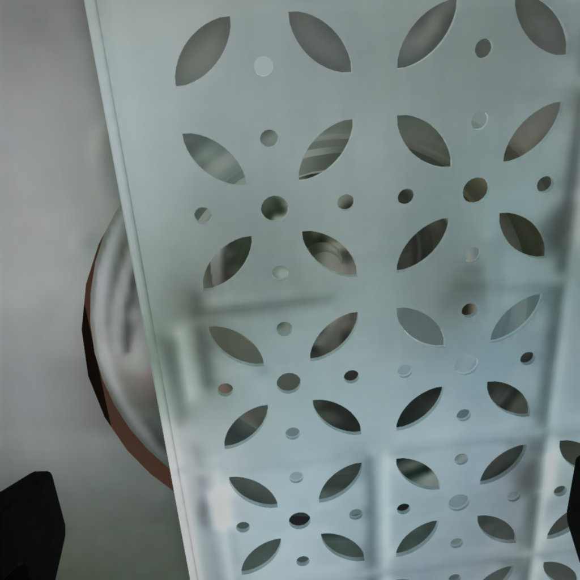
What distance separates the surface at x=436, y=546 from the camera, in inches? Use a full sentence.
In this image, the depth of the surface at x=436, y=546 is roughly 6.6 inches.
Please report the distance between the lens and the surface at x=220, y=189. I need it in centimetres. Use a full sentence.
Measured from the camera, the surface at x=220, y=189 is 12.3 centimetres away.
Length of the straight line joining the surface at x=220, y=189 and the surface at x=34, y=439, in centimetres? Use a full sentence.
A string stretched from the surface at x=220, y=189 to the surface at x=34, y=439 would measure 7.8 centimetres.
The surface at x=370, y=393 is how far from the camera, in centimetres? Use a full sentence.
The range from the camera to the surface at x=370, y=393 is 14.6 centimetres.
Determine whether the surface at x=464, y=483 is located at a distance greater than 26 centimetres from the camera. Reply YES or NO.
NO
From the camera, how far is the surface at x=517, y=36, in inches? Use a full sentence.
The surface at x=517, y=36 is at a depth of 4.6 inches.
